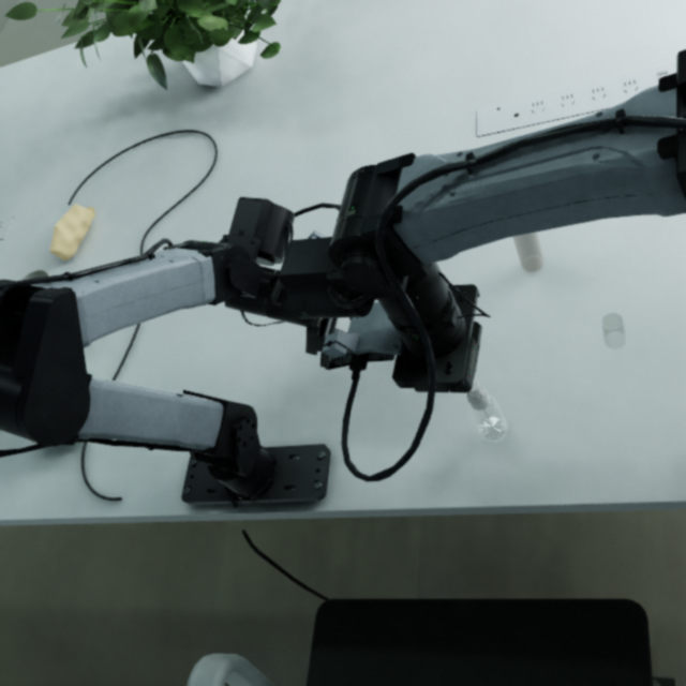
Find the real distance, not the image one, between the clear pump bottle at (483, 411) and the surface at (54, 472). [inches]
Answer:
25.7 in.
What depth would a depth sensor at the camera report for the green potted plant at (198, 26) in inches?
Answer:
46.8 in.
please estimate depth for the surface at (566, 338)
[inches]
Answer:
33.7 in.
How far apart are the green potted plant at (198, 26) and the surface at (506, 359) in real space, point to point in inches?
Answer:
30.1 in.
Where along the depth axis is the clear pump bottle at (483, 411), counting from the camera in inches?
Answer:
30.2 in.
Depth to the clear bottle cover at (615, 327), please. [inches]
Answer:
31.3 in.
I'd like the distance from the camera to the surface at (288, 685). [inches]
Answer:
59.5 in.
Estimate how far the surface at (66, 241) lies from the clear bottle cover at (615, 327) in the physical scene. [inches]
Answer:
37.3 in.
